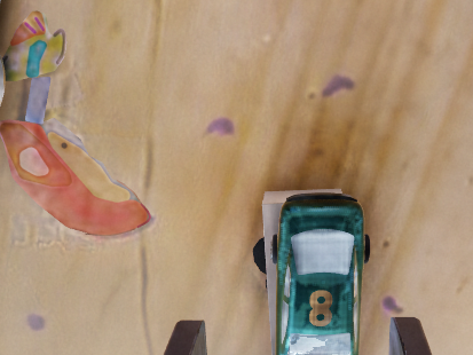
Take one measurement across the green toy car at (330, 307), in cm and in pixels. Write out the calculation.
Physical size ≈ 2.5 cm
Edges: (276, 307), (360, 307)
Size in pixels = 360 - 276 = 84 px
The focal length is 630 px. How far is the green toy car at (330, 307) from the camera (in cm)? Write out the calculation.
Distance from the camera = focal length · physical size / size in pixels = 630 · 2.5 / 84 = 18.8 cm
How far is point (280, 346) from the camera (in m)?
0.187
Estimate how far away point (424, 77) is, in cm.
19.2
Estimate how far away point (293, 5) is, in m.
0.185
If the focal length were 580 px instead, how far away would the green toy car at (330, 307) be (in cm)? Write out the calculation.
Distance from the camera = focal length · physical size / size in pixels = 580 · 2.5 / 84 = 17.3 cm
